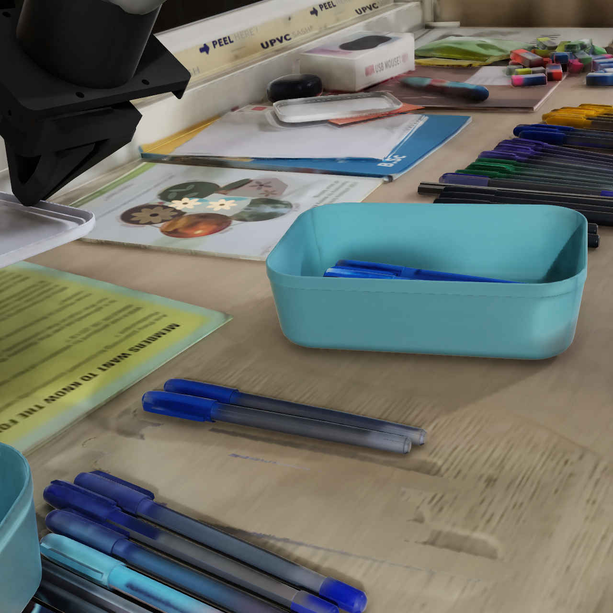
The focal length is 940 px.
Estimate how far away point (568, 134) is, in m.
0.845
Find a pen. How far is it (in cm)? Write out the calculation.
Location: (315, 428)
Edges: (210, 411), (411, 446)
Size in pixels = √((411 − 210)² + (446 − 411)²) = 204 px
Real size ≈ 10.3 cm
Depth = focal length × real size / size in pixels = 940 × 10.3 / 204 = 47.5 cm
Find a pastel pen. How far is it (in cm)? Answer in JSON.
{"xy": [148, 592], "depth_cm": 35.2}
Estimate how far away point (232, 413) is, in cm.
46.2
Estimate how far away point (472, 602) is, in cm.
34.6
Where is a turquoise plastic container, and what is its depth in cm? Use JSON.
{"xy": [495, 241], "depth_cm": 58.5}
